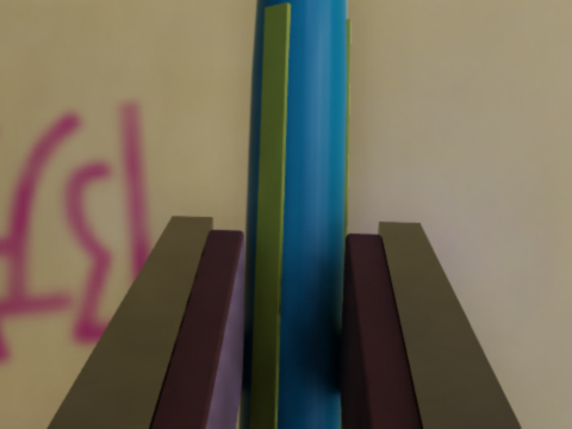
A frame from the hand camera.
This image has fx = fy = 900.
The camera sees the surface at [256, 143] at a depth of 8.7 centimetres.
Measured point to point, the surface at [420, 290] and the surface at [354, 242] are 1.2 centimetres apart.
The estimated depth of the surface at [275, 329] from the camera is 8.2 centimetres.
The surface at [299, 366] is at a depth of 8.1 centimetres.
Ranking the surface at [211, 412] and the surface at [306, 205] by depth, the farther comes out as the surface at [306, 205].
